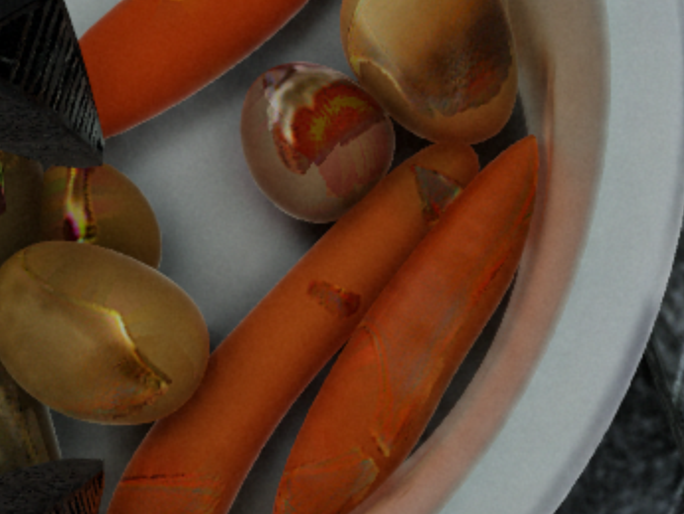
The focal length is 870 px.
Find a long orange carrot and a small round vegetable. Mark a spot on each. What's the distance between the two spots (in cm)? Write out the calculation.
Long orange carrot: pixel (465, 248), depth ≈ 20.0 cm
Small round vegetable: pixel (348, 139), depth ≈ 19.8 cm
Offset across the image ≈ 3.7 cm
Depth offset = 20.0 − 19.8 = 0.2 cm
Distance = √(offset across the image² + depth offset²) = √(3.7² + 0.2²) = 3.7 cm
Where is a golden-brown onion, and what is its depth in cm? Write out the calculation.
Position in the image: (431, 24)
Edge pixels: (342, 42), (515, 42)
Span in the image = 515 − 342 = 173 px
Actual span ≈ 4.2 cm
Depth = focal length × actual span / span in the image = 870 × 4.2 / 173 = 21.1 cm
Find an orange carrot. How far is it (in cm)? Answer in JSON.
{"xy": [174, 483], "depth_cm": 19.7}
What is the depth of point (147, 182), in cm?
23.5
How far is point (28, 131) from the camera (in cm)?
15.3
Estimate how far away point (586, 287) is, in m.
0.13
